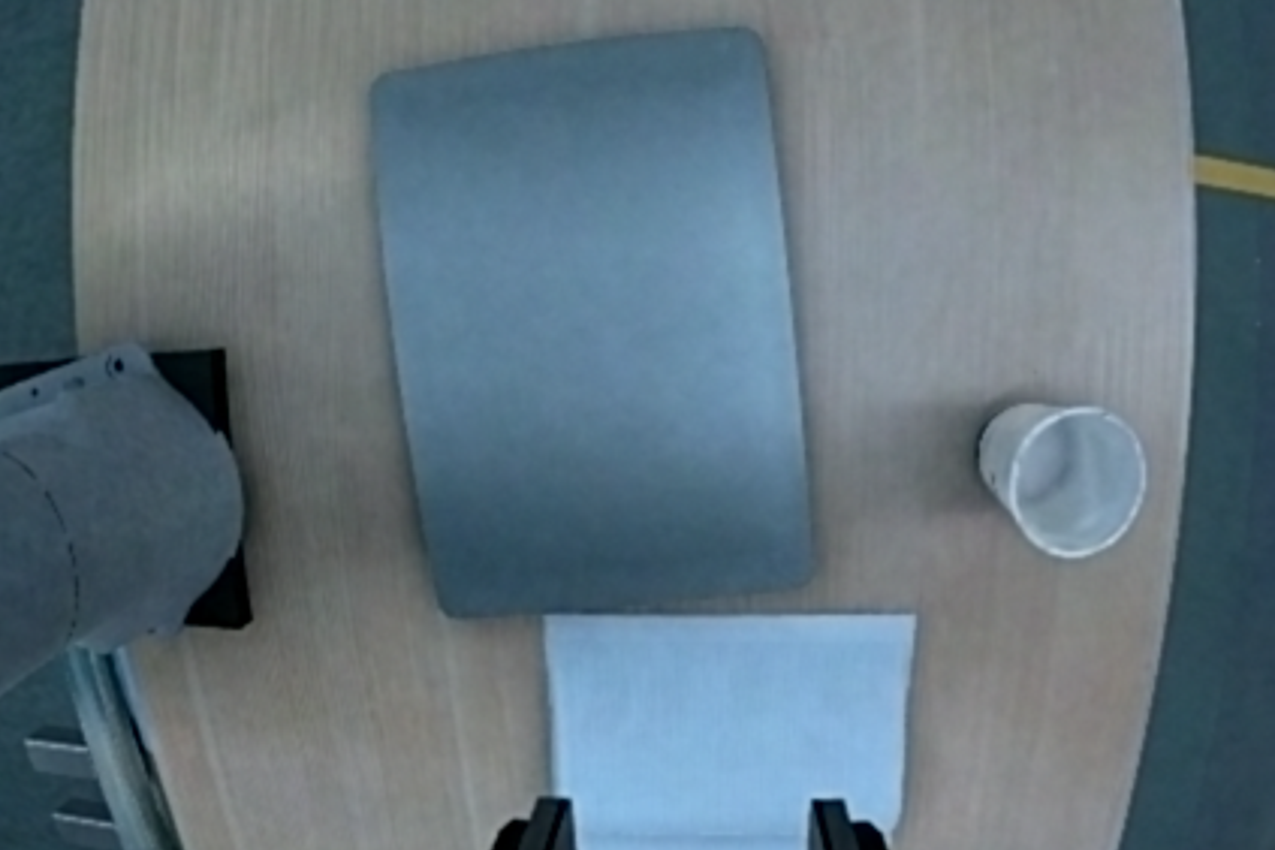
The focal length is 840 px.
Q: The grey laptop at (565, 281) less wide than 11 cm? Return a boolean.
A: false
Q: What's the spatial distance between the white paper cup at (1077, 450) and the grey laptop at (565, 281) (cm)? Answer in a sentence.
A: distance from the white paper cup at (1077, 450) to the grey laptop at (565, 281) is roughly 29.2 cm
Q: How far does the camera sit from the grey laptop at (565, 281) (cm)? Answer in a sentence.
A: The grey laptop at (565, 281) sits 41.9 cm from the camera.
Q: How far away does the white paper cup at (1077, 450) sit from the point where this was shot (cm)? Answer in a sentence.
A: The range from the camera to the white paper cup at (1077, 450) is 43.9 cm.
